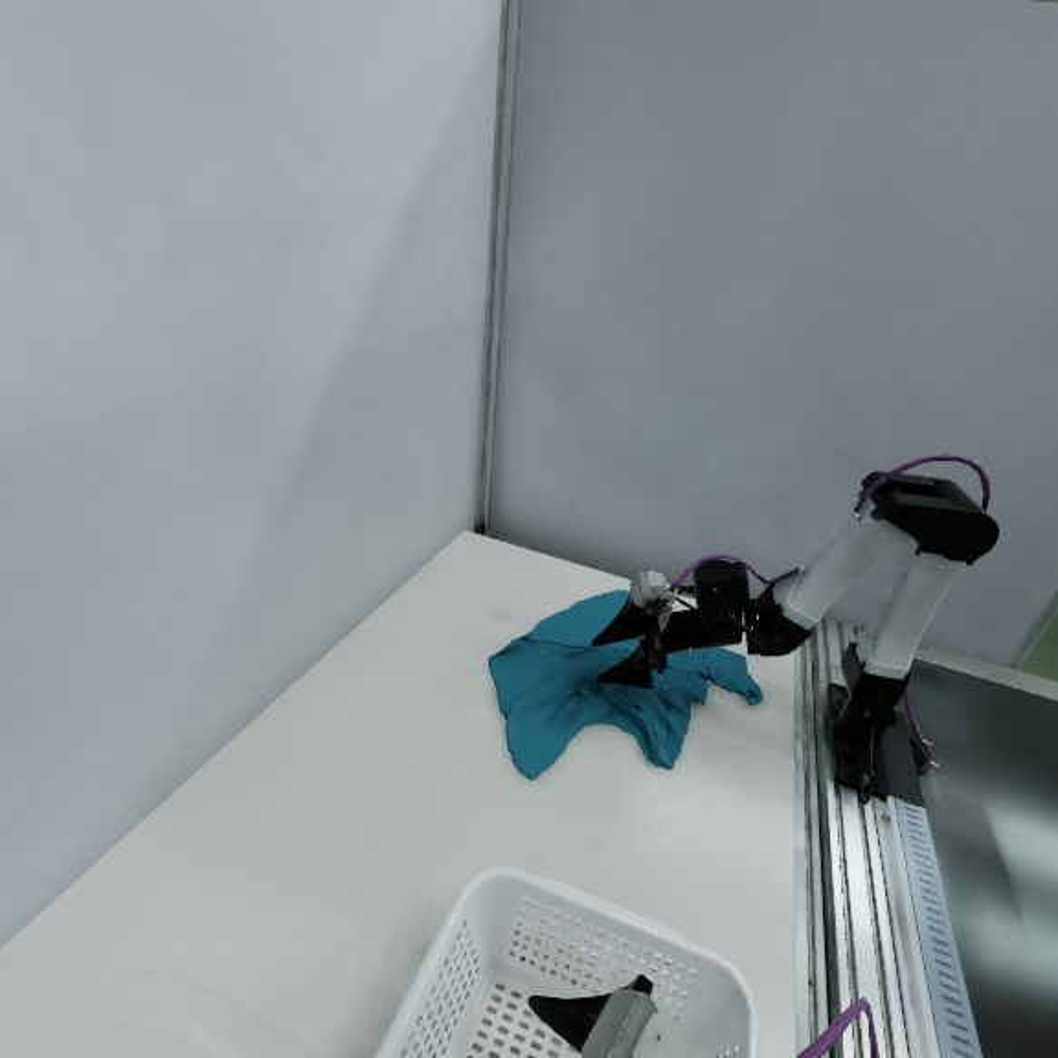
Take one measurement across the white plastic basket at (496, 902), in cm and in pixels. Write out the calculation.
Actual span ≈ 25.4 cm
Opposite edges: (422, 961), (730, 961)
Apparent span = 730 − 422 = 308 px
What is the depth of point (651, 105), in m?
0.850
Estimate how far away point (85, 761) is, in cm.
53.3
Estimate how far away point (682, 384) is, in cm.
101.8
